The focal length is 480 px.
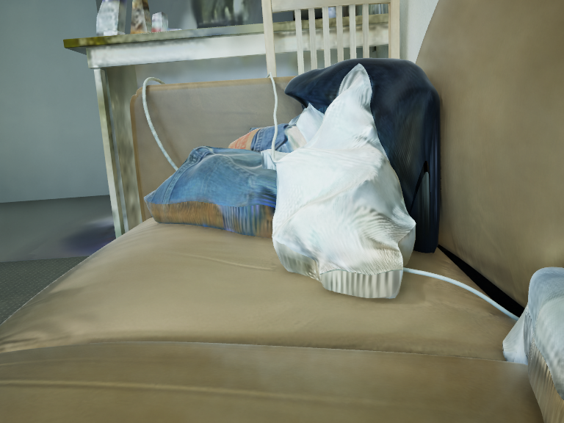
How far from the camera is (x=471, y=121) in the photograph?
547 mm

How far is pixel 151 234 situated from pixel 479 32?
1.593ft

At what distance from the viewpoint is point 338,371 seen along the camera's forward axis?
31.0 centimetres

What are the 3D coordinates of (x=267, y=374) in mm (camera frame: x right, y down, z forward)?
(-9, 100, 294)

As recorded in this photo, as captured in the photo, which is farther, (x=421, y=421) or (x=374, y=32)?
(x=374, y=32)

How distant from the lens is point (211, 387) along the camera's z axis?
0.265 m

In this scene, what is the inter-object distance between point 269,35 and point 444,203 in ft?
3.858

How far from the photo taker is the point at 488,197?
20.33 inches

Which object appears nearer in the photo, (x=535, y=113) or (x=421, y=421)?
(x=421, y=421)

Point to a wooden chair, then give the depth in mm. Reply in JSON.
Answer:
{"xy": [270, 64], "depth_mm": 1679}

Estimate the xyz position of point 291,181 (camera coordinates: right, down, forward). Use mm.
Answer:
(12, -37, 572)

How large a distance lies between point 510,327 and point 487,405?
182 millimetres

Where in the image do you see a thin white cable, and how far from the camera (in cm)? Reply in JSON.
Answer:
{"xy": [499, 307], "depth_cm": 47.2}

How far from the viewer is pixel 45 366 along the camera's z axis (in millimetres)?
298

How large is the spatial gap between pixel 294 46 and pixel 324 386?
170.8 centimetres

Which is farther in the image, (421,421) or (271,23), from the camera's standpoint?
(271,23)

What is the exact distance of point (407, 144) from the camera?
62.4 centimetres

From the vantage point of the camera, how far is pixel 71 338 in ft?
1.300

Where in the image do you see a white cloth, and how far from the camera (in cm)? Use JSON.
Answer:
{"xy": [336, 232], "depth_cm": 47.7}

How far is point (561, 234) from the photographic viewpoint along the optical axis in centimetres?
40.8
